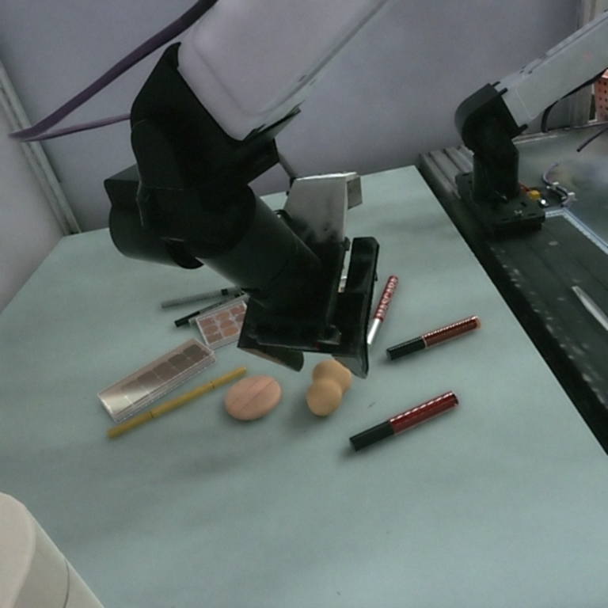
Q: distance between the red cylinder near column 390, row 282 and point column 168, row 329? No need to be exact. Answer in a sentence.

The segment joining the red cylinder near column 390, row 282 and point column 168, row 329 has a length of 11 inches.

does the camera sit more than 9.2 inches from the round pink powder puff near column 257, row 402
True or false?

true

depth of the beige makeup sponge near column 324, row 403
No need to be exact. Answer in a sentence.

The estimated depth of the beige makeup sponge near column 324, row 403 from the camera is 19 inches.

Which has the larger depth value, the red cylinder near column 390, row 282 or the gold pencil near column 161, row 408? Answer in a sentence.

In terms of distance to the camera, between the red cylinder near column 390, row 282 and the gold pencil near column 161, row 408 the larger belongs to the red cylinder.

